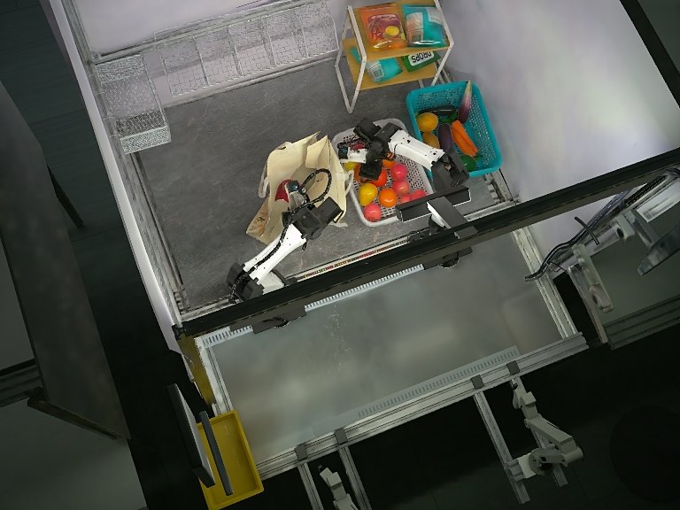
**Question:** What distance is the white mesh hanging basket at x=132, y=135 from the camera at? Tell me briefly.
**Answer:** Maybe 7.1 ft.

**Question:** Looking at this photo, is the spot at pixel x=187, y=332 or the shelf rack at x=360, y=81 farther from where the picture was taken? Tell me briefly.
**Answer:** It would be the shelf rack at x=360, y=81.

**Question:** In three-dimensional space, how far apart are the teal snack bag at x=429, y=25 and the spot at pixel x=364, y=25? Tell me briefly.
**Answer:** I get 0.7 ft.

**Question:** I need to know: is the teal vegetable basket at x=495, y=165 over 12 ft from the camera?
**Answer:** no

